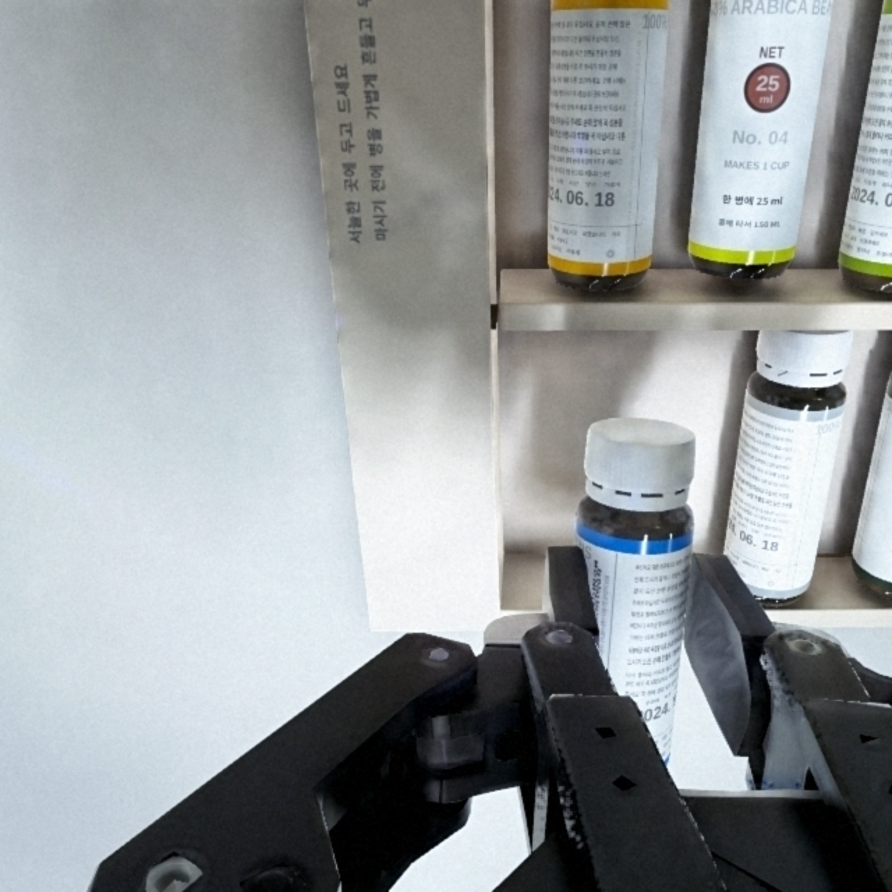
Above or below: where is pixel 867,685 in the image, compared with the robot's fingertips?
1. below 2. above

1

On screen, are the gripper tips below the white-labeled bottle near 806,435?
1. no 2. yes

2

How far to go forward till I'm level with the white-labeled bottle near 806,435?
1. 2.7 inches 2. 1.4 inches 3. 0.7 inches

2

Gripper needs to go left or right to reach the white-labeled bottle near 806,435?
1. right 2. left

1

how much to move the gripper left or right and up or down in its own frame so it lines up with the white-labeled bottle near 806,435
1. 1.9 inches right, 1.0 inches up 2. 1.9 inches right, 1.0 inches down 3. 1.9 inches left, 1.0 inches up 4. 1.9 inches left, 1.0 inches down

1

